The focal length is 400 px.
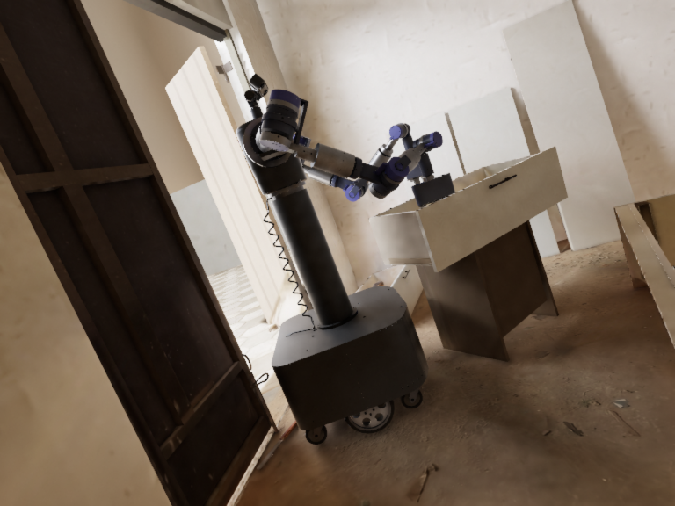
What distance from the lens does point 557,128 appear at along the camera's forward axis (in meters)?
2.568

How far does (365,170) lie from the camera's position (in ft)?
4.224

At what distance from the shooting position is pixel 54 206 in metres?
1.187

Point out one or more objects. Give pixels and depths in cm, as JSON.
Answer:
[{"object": "cream wooden drawer", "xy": [516, 181], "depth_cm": 164.0}, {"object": "tall white panel", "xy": [549, 84], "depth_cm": 256.0}]

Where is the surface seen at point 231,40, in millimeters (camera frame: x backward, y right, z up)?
(-2537, -674, 1350)

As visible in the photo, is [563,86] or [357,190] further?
[563,86]

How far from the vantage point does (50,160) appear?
3.883 feet

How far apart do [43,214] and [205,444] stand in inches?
36.83

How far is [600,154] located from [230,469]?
2.703 metres

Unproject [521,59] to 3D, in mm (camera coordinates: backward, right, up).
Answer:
(-2597, 1199, 1262)

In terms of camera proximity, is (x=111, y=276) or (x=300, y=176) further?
(x=300, y=176)

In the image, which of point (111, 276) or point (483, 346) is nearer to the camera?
point (111, 276)

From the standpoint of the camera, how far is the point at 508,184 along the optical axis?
1.617 m

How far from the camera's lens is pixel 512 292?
175.8 centimetres

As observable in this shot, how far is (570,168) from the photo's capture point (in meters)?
2.564

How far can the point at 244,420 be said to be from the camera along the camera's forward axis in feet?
5.569

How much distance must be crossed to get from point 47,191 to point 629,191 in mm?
2978

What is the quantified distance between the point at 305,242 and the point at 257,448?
88.7 cm
